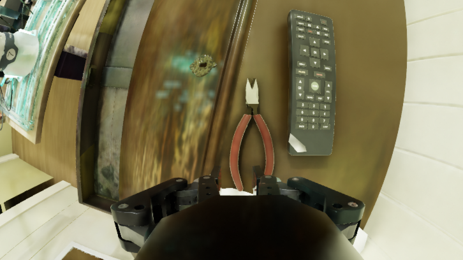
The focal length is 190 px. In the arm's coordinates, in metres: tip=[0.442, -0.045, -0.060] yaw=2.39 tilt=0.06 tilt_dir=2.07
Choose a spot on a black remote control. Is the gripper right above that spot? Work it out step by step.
Black remote control: pixel (302, 120)
Going straight down, the gripper lands at: (234, 166)
Gap right in the image ≈ 0.069 m
Gap up in the image ≈ 0.051 m
Image right, in the arm's axes = (cos(yaw), sin(yaw)) = (cos(2.39), sin(2.39)) = (-0.731, 0.683)
Image up, in the arm's axes = (-sin(yaw), cos(yaw)) = (-0.683, -0.731)
Move = gap right * image right + gap up * image up = 0.069 * (-0.731, 0.683) + 0.051 * (-0.683, -0.731) = (-0.085, 0.010) m
Target = tip + move = (0.442, -0.045) + (-0.085, 0.010) = (0.357, -0.035) m
Distance to move = sqrt((-0.085)^2 + 0.010^2) = 0.086 m
Lined up (within 0.02 m)? 0.086 >= 0.02, so no
